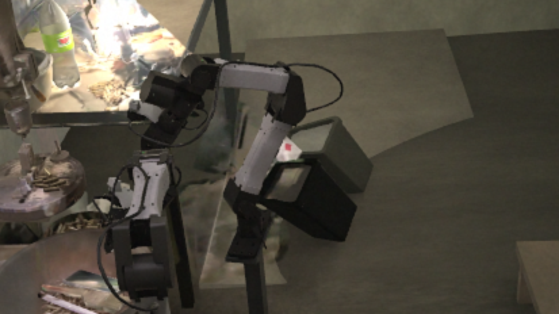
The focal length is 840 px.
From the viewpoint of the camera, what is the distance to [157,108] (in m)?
1.941

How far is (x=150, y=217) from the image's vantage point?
140.5 centimetres

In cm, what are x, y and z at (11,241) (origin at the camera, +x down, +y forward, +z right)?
(26.6, 260.5, -84.2)

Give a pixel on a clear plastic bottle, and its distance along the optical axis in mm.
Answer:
[53,18], 2229 mm

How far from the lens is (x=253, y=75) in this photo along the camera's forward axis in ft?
6.265

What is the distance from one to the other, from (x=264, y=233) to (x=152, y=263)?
29.89 inches

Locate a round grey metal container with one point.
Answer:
[7, 294]

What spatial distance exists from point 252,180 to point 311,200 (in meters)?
0.394

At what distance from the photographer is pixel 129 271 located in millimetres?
1395

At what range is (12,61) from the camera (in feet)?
5.085

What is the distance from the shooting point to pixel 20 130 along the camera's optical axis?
5.338 feet

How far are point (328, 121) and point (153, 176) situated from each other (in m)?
1.255

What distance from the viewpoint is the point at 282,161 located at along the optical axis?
97.96 inches

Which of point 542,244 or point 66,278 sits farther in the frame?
point 542,244

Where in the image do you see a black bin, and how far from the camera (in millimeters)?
(317, 210), 2419 millimeters

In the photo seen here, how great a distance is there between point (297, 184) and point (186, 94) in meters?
0.643

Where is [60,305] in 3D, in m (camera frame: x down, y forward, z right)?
(0.327, 1.835, -0.484)

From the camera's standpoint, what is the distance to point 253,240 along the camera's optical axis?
210.3cm

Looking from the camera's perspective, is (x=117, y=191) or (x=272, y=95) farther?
(x=272, y=95)

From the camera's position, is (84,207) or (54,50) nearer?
(54,50)
